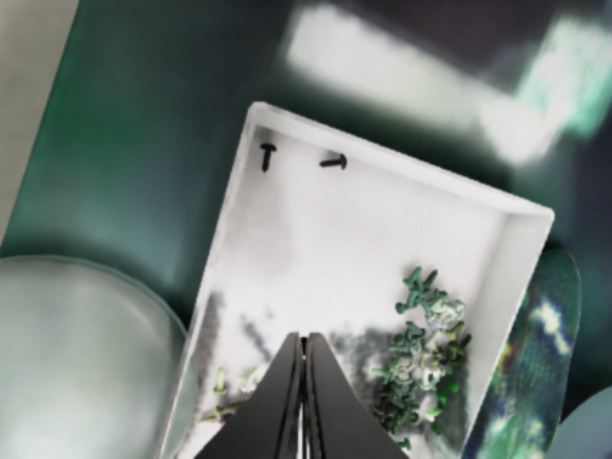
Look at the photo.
distance the screws seen at (396, 395) to point (442, 227):
7.1 cm.
far object the screws seen at (396, 395) vs point (12, 327):
The screws seen at (396, 395).
point (311, 299) distance to camera:
11.8 cm.
camera-to-point (195, 105) distance:
10.0 cm.
point-to-point distance point (195, 105)–point (311, 299):
7.8 cm.
